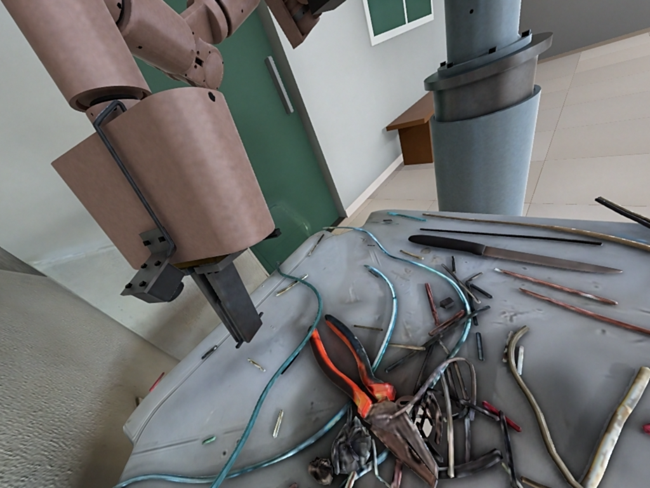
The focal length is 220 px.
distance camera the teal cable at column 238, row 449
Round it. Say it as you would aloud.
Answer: Twenty centimetres.
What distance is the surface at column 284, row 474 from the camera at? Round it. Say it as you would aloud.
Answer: Twenty-one centimetres.
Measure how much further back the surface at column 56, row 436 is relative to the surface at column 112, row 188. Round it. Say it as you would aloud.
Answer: Twenty-two centimetres.
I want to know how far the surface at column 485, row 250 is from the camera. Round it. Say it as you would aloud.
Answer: Thirty-two centimetres.
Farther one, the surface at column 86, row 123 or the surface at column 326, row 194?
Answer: The surface at column 326, row 194.
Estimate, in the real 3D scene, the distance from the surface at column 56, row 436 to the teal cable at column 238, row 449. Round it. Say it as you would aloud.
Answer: Forty-four centimetres.
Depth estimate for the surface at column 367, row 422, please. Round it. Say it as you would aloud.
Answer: Twenty-two centimetres.
